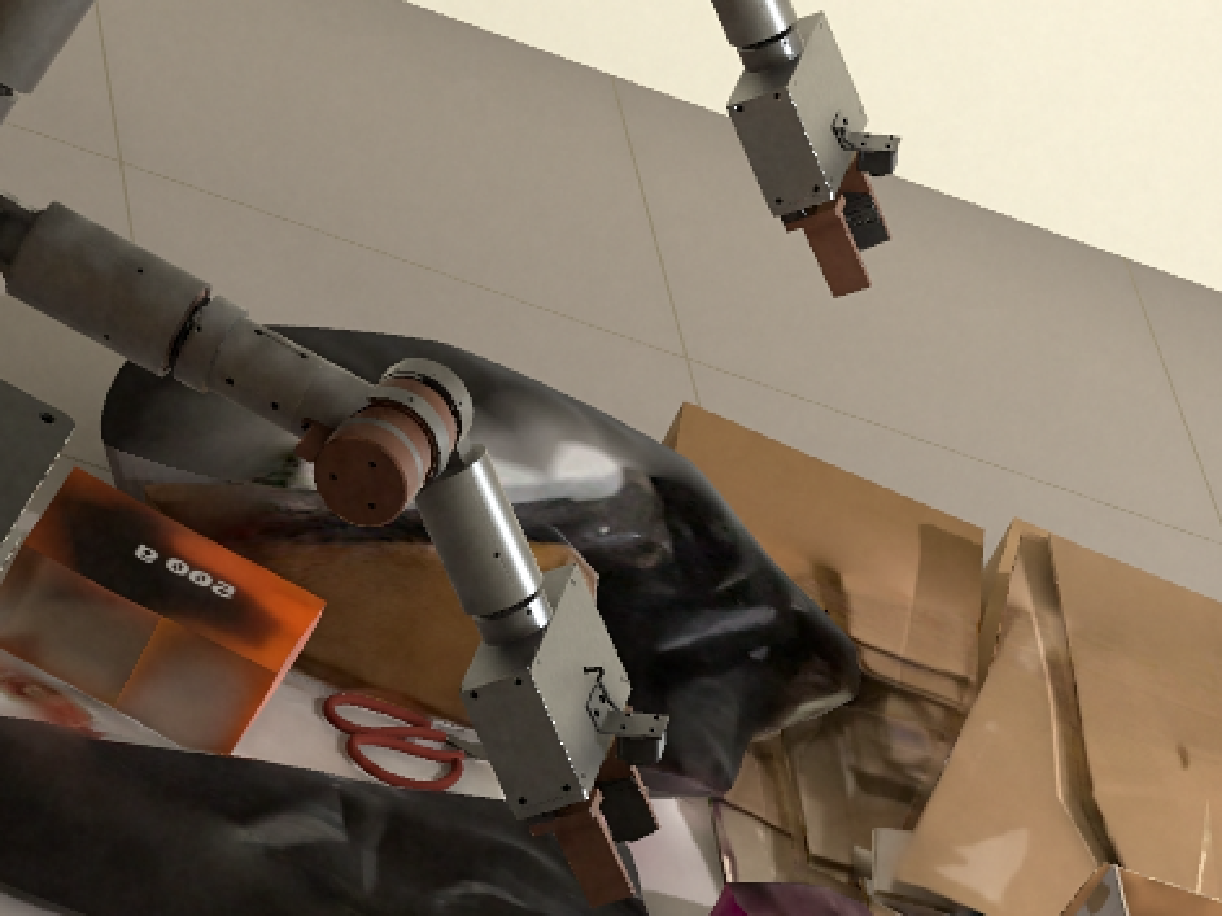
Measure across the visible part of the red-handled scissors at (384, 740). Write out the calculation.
True size ≈ 11.3 cm
Edges: (321, 711), (461, 776)
Apparent size = sqrt((461 - 321)^2 + (776 - 711)^2) = 154 px
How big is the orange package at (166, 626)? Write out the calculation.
True size ≈ 20.8 cm
Edges: (21, 547), (277, 686)
Apparent size = sqrt((277 - 21)^2 + (686 - 547)^2) = 291 px
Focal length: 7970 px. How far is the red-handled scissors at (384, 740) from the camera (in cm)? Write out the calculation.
Depth = focal length * true size / apparent size = 7970 * 11.3 / 154 = 584.8 cm
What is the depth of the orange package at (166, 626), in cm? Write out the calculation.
Depth = focal length * true size / apparent size = 7970 * 20.8 / 291 = 569.7 cm
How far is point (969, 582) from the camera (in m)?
6.21
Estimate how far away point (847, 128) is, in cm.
526.4
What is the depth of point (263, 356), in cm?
435.8
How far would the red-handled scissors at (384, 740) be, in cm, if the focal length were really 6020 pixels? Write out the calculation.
Depth = focal length * true size / apparent size = 6020 * 11.3 / 154 = 441.7 cm
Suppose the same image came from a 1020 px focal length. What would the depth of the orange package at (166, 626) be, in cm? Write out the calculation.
Depth = focal length * true size / apparent size = 1020 * 20.8 / 291 = 72.9 cm
